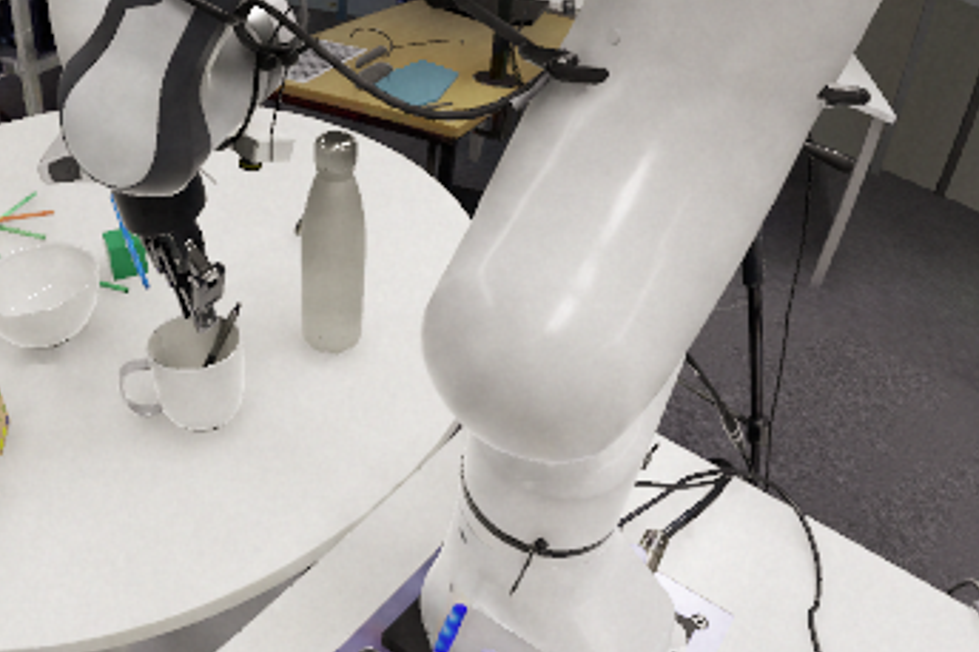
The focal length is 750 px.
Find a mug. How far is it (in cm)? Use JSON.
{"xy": [180, 365], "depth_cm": 75.8}
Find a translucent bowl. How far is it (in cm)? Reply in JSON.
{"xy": [46, 314], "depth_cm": 75.3}
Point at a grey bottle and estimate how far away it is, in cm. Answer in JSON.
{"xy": [337, 303], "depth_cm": 79.6}
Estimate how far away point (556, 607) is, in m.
0.464
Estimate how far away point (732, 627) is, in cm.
60.1
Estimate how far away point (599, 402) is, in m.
0.268
